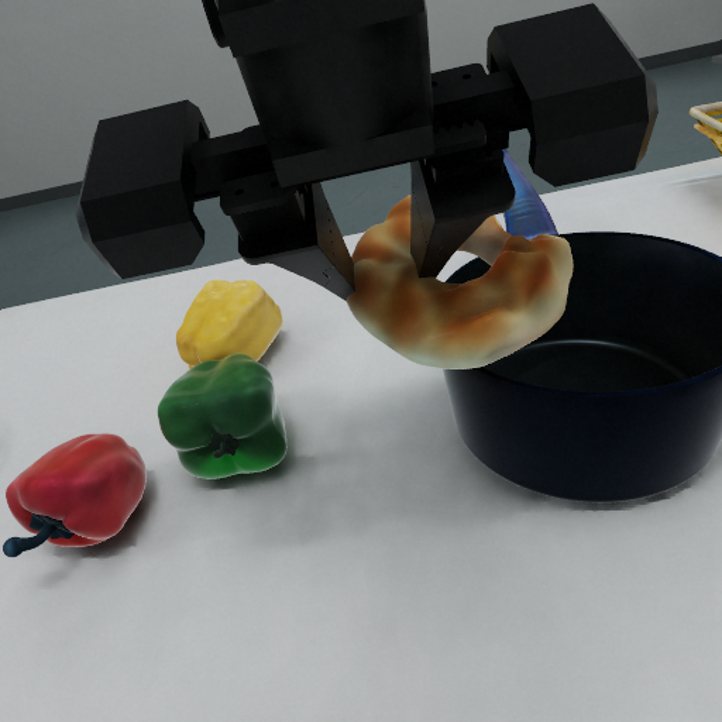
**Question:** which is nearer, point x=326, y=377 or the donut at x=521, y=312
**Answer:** Of point x=326, y=377 and the donut at x=521, y=312, the shallower in depth is the donut at x=521, y=312.

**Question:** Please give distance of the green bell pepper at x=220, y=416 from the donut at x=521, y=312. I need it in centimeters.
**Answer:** From the green bell pepper at x=220, y=416 to the donut at x=521, y=312 it is 18.7 cm.

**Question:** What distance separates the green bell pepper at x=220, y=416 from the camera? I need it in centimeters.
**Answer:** The camera is separated from the green bell pepper at x=220, y=416 by 32.6 cm.

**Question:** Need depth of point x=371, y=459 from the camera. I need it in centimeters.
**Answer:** The distance between the camera and point x=371, y=459 comes out to 36.0 cm.

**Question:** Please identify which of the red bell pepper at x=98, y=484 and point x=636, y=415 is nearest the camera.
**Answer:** From the camera's viewpoint, the closer of the red bell pepper at x=98, y=484 and point x=636, y=415 is point x=636, y=415.

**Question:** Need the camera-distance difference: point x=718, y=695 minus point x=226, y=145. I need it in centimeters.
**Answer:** The depth gap between point x=226, y=145 and the farther point x=718, y=695 is 3.2 cm.

